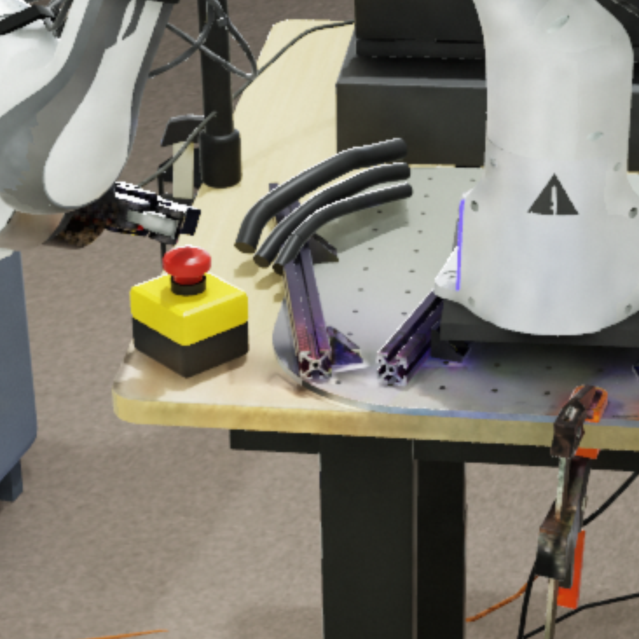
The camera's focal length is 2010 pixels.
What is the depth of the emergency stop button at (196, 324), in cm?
160.8
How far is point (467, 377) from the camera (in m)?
1.57
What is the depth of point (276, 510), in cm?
340.7
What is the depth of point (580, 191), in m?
1.52
